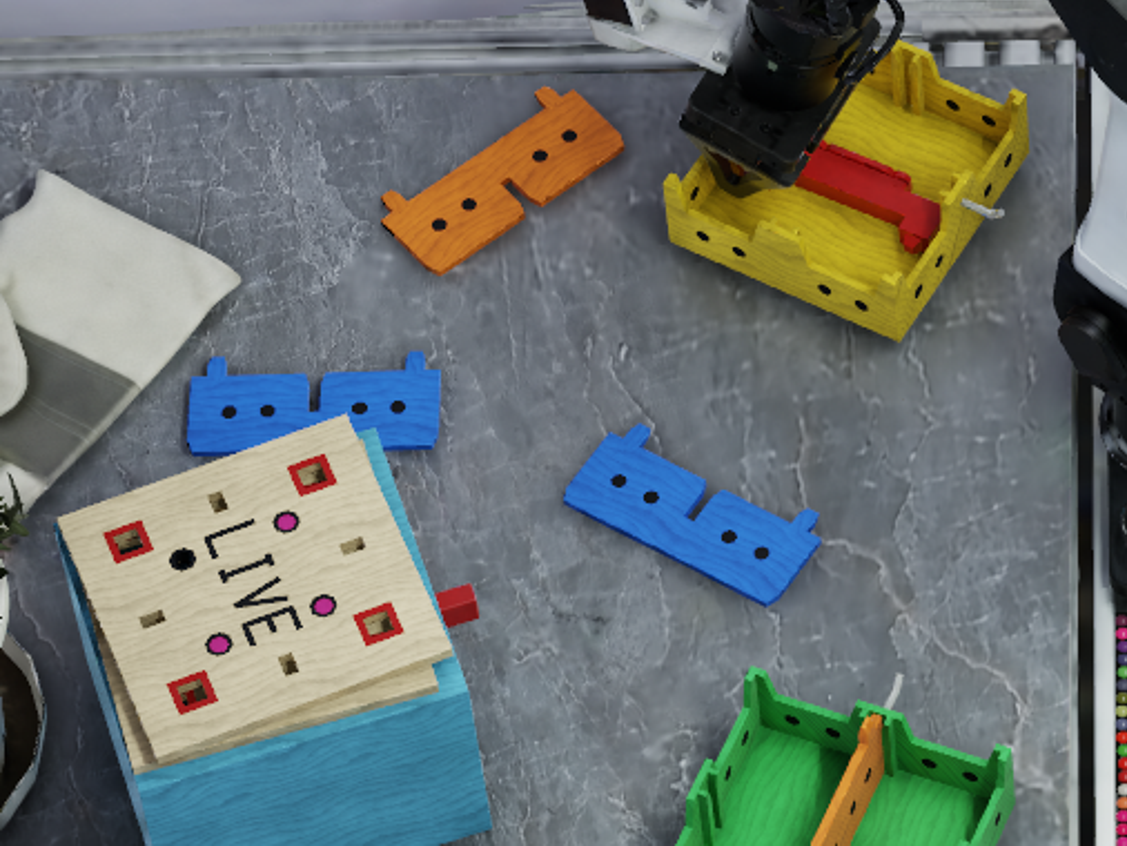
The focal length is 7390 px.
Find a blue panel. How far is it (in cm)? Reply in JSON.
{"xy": [626, 477], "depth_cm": 382.0}
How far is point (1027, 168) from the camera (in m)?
3.941
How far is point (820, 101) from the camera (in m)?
3.824
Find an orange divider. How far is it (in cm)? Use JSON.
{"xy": [464, 192], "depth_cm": 393.2}
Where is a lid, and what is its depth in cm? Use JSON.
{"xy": [230, 551], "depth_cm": 363.1}
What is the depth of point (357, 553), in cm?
362.9
